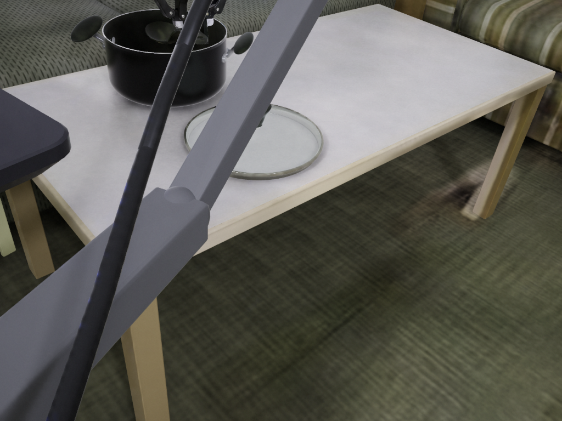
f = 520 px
Operator: What's the z-distance of the spot at (434, 69) from the camera?
Robot: 3.9 feet from the camera.
Operator: From the camera's viewpoint, is the spot at (86, 387) closer in than the spot at (550, 205)? (yes/no)
Robot: Yes.
Operator: checking depth order, the spot at (426, 200) or the spot at (546, 385) nearer the camera?
Robot: The spot at (546, 385) is closer to the camera.
